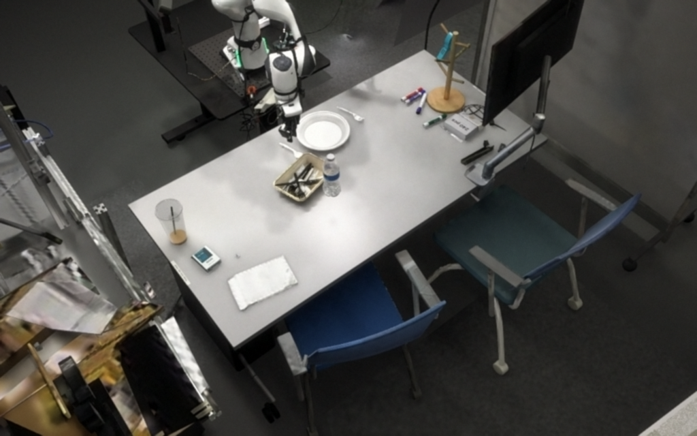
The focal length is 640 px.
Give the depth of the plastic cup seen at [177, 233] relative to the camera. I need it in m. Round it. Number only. 2.3
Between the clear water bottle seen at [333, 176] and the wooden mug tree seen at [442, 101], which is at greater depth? wooden mug tree
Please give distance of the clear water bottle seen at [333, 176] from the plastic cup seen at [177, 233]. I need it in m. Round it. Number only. 0.6
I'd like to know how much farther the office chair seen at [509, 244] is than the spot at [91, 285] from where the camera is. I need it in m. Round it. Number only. 0.6
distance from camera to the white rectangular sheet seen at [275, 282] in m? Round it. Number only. 2.2
